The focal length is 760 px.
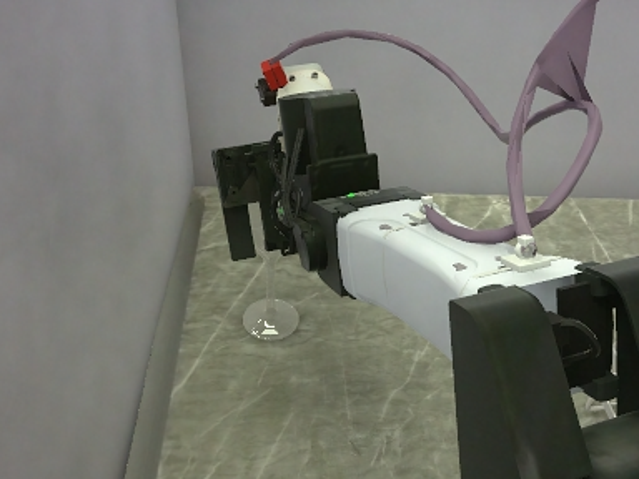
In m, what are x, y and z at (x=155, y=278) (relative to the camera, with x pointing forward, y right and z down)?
(0.867, -0.185, 0.044)

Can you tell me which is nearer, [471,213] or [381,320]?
[381,320]

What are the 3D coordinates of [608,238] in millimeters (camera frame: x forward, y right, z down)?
(1045, 403, -1)

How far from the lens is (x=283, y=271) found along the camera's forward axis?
0.969 m

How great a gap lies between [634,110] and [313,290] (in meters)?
0.503

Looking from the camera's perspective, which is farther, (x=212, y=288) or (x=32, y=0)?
(x=212, y=288)

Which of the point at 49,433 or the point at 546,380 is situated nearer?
the point at 546,380

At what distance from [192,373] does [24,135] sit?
1.457 feet

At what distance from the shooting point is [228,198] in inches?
25.59

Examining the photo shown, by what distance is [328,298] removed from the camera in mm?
937

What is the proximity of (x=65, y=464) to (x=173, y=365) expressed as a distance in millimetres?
296

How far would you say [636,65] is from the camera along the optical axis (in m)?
0.972

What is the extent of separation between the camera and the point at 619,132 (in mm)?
1039

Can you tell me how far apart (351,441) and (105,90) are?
42.1 centimetres

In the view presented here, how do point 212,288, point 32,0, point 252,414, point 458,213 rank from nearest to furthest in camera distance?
point 32,0, point 252,414, point 212,288, point 458,213

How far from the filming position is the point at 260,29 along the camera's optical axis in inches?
37.20

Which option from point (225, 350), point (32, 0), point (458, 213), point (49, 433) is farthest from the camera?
point (458, 213)

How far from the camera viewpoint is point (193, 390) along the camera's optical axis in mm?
827

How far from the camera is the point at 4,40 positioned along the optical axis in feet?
1.380

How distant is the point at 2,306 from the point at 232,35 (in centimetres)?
60.3

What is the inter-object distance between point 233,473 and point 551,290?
0.487 m

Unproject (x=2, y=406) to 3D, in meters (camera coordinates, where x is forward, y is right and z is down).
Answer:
(0.431, -0.177, 0.093)

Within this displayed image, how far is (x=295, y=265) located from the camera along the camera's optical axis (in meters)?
0.979
